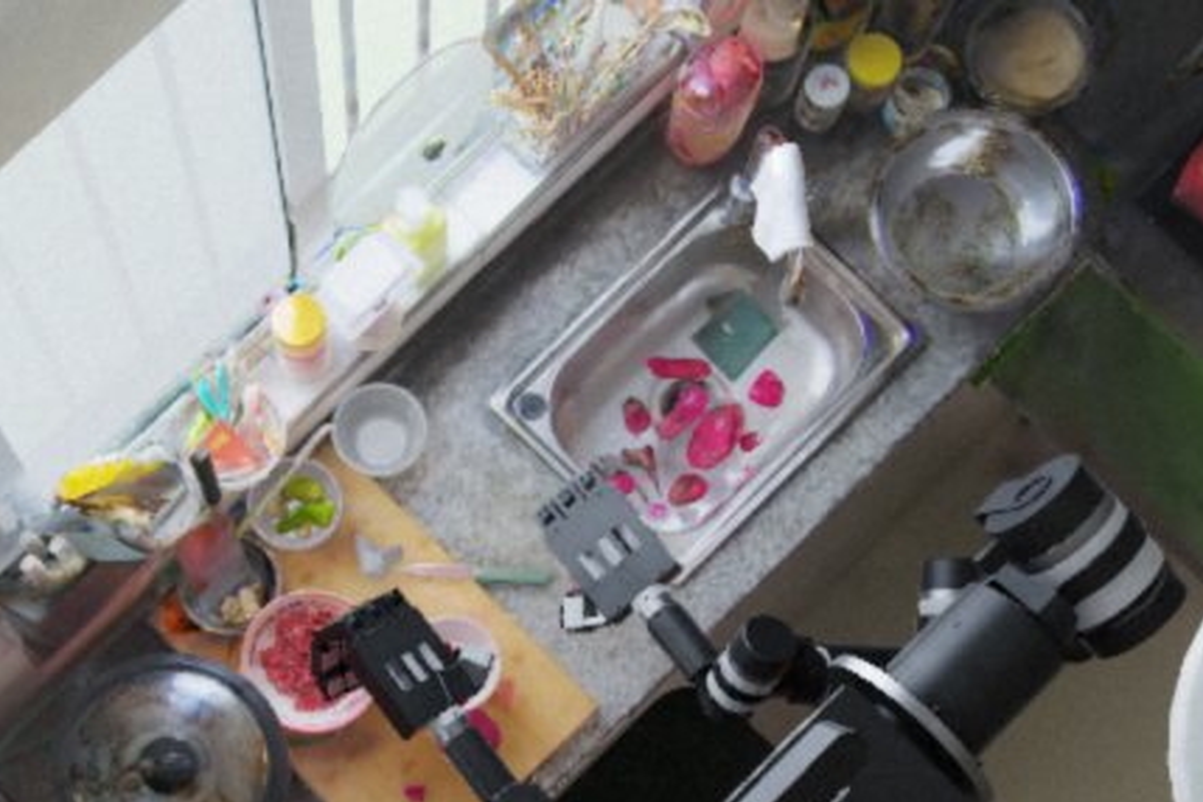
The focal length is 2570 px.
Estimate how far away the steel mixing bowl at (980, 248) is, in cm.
334.8
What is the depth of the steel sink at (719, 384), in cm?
343.0
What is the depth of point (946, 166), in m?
3.452
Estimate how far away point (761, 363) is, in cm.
358.6
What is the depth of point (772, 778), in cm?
238.1
